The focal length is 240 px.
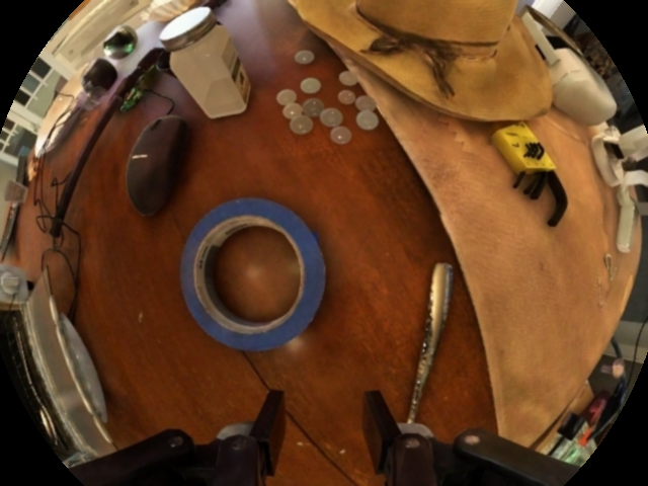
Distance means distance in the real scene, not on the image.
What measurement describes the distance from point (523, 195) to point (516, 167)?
0.030 m

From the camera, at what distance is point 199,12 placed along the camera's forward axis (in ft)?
0.299

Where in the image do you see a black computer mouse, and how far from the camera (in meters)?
(151, 189), 0.166 meters

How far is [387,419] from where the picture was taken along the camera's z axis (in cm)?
6.7

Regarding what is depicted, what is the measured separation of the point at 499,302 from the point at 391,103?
0.689 ft

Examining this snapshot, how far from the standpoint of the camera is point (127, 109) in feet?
0.663

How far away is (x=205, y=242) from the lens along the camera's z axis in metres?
0.154

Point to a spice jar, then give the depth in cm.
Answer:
(223, 80), 14.3 cm

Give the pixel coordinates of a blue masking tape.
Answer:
[219,224]

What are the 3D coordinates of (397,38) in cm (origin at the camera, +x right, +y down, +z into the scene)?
(7.6, -21.1, 17.1)

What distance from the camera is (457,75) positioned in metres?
0.181

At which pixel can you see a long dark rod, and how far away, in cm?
(148, 58), 18.7 cm

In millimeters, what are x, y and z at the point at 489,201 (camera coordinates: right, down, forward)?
(153, -38, 178)

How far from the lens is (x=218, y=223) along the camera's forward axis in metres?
0.155

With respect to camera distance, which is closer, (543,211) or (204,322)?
(204,322)

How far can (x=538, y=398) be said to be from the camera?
15.0cm

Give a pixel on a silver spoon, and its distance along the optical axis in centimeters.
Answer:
(433, 322), 16.3 centimeters

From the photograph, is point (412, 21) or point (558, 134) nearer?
point (412, 21)

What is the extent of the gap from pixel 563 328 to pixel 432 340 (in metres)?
0.196

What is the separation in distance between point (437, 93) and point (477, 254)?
164 mm

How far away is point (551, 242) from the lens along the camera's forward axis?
0.171 m
